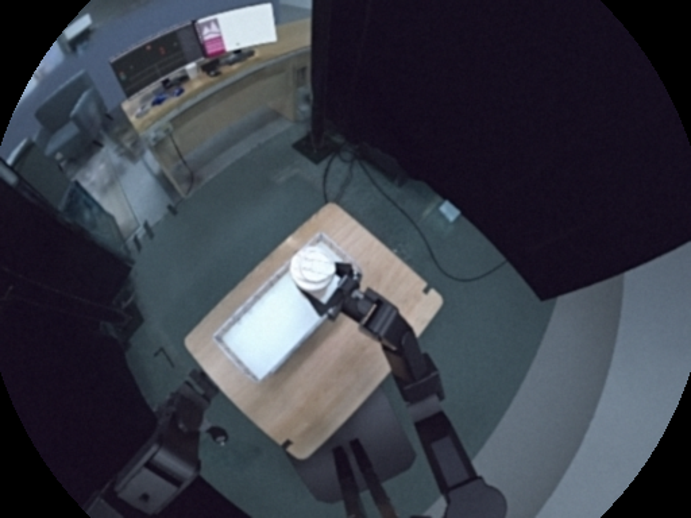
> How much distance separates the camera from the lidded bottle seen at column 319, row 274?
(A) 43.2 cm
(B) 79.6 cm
(A)
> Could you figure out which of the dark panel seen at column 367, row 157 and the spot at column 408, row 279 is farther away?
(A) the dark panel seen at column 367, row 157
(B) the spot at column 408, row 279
(A)
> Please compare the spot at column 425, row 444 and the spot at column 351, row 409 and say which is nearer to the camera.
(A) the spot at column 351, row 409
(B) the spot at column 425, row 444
(B)
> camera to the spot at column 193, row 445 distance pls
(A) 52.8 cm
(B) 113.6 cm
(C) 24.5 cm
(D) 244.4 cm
(C)
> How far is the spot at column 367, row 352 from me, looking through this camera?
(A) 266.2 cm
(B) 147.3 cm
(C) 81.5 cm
(C)
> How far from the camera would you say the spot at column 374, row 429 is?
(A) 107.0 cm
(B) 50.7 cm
(A)
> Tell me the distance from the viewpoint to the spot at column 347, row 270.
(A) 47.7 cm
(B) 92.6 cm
(A)
